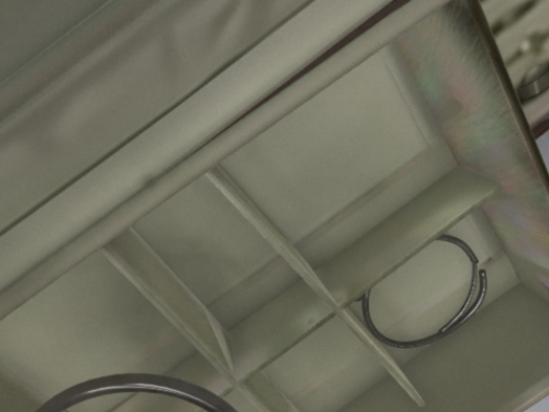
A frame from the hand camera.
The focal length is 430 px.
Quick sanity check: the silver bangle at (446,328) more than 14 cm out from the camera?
yes
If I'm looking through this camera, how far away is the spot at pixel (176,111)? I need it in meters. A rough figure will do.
0.13 m
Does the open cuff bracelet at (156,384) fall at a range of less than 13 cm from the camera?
yes
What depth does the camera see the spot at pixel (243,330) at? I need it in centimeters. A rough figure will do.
21 cm
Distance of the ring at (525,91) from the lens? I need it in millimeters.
188 mm
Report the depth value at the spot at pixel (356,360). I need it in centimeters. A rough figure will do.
24 cm
